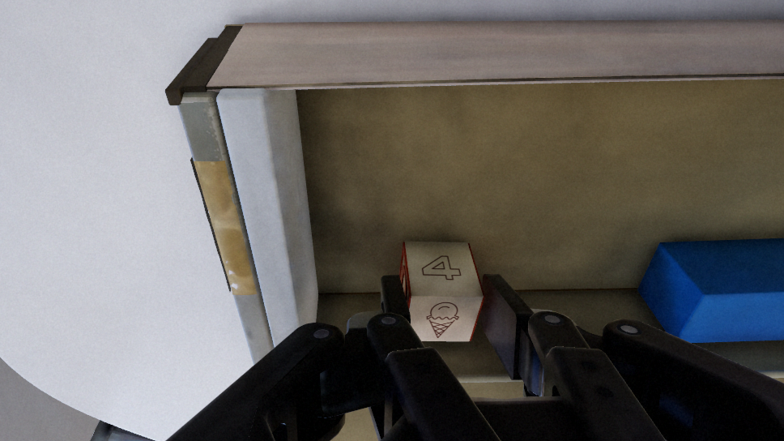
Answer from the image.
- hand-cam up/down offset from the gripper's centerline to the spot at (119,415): down: 113 mm
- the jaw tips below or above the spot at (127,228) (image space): below
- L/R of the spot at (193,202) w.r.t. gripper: left
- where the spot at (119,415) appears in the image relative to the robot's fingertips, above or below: below
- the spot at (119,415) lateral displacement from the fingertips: left: 180 mm
